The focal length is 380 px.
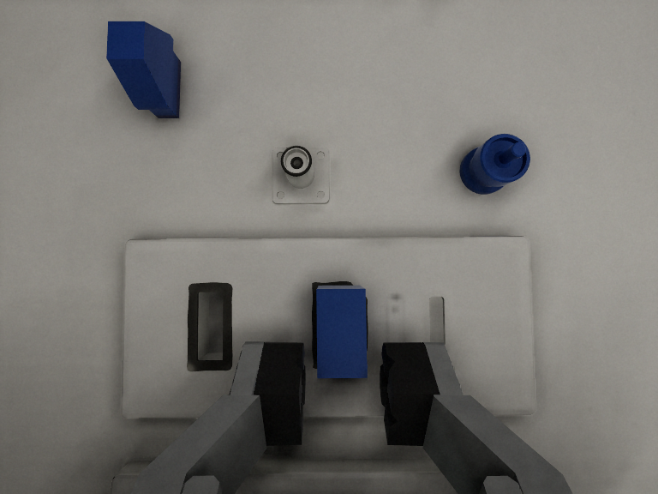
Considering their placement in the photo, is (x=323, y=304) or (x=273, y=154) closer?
(x=323, y=304)

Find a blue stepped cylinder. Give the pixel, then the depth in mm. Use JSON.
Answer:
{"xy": [489, 166], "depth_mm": 105}

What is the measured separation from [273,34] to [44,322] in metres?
0.114

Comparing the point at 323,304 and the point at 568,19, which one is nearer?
the point at 323,304

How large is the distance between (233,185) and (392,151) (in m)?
0.051

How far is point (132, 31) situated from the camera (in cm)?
9.4

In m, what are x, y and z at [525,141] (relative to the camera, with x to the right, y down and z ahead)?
(0.062, -0.033, 0.119)

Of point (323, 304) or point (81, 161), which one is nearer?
point (323, 304)

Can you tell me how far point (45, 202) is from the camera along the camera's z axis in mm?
118

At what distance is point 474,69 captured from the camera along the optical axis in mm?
121

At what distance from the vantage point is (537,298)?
0.116 m

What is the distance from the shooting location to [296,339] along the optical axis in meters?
0.107

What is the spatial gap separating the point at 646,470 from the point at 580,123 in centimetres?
10.7

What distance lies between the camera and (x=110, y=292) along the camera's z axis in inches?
4.59

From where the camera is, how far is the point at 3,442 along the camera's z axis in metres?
0.114

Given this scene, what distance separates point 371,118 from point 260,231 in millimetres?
50

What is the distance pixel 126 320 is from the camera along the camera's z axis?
0.108 m

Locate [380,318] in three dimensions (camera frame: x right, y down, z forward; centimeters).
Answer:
(1.5, 2.0, 10.7)
